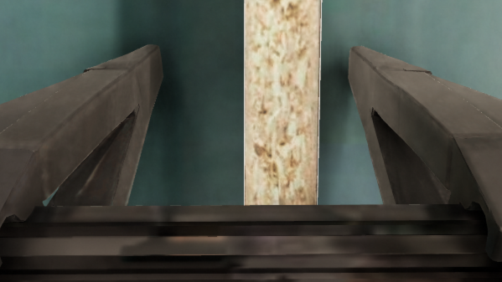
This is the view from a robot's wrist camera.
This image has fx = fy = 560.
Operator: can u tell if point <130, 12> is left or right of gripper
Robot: Left, that's it.
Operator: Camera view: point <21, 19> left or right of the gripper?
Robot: left
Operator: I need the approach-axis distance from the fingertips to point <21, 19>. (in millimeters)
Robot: 12 mm more.
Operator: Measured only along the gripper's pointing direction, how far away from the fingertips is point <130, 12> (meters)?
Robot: 0.013 m.
